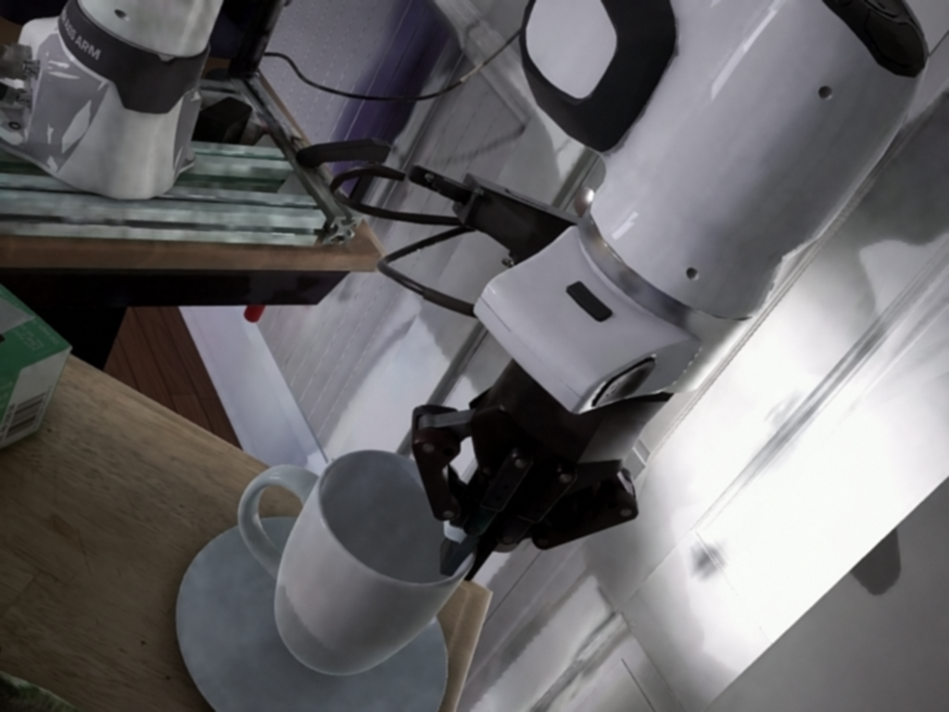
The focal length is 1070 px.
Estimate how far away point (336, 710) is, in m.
0.624
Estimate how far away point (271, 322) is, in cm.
204.4
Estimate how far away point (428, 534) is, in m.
0.619
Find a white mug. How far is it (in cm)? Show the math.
Position in the image: (366, 534)
Edge pixels: (285, 464), (413, 639)
Size in pixels = √((413 − 285)² + (639 − 464)²) = 217 px
Real size ≈ 11.8 cm
Depth = focal length × real size ÷ size in pixels = 1070 × 11.8 ÷ 217 = 58.2 cm
